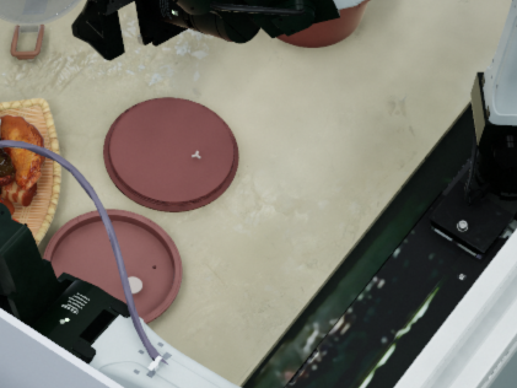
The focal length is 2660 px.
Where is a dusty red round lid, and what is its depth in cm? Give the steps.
Location: (192, 141)
Opposite edges: (103, 154), (239, 154)
Size in pixels = 239 - 103 = 136 px
Physical size ≈ 14.5 cm
Distance from the camera = focal length · physical size / size in pixels = 2660 · 14.5 / 136 = 283.6 cm
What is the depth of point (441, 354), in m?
1.581
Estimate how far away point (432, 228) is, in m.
2.817
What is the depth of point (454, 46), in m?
2.948
